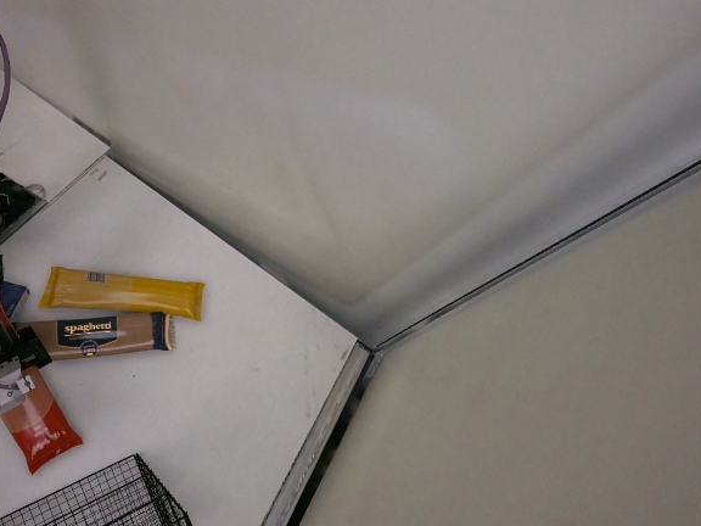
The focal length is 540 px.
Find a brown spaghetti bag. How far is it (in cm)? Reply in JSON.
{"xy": [107, 336], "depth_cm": 99.9}
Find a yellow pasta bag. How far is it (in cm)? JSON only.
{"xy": [88, 294], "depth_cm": 101.5}
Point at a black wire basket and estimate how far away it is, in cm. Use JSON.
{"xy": [162, 504], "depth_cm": 87.4}
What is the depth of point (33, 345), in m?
0.834
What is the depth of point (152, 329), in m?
1.036
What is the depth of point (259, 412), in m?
1.092
